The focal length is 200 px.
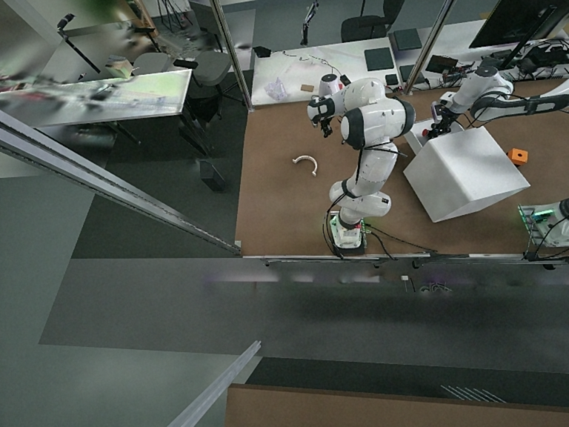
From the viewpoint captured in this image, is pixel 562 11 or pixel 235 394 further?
pixel 562 11

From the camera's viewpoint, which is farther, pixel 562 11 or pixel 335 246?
pixel 562 11

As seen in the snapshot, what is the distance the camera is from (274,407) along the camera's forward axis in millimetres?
932

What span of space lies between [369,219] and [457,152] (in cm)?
51.1

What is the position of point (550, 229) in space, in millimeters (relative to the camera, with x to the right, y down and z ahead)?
(1307, 78, 980)

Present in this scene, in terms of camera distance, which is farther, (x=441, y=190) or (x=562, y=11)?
(x=562, y=11)

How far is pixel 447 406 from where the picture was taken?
0.86 meters

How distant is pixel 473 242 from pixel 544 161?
70.7cm

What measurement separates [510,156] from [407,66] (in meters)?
0.97

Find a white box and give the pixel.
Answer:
[456,181]

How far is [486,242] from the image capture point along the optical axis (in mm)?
1067

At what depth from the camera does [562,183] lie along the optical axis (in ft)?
3.69

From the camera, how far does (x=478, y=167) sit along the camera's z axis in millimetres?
909

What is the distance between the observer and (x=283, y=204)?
4.214 ft

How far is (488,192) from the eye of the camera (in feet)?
2.83

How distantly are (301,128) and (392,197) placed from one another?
2.607ft

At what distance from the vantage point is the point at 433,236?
1.11 metres

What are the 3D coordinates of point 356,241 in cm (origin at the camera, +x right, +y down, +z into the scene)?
(39.4, 15.2, 109.0)
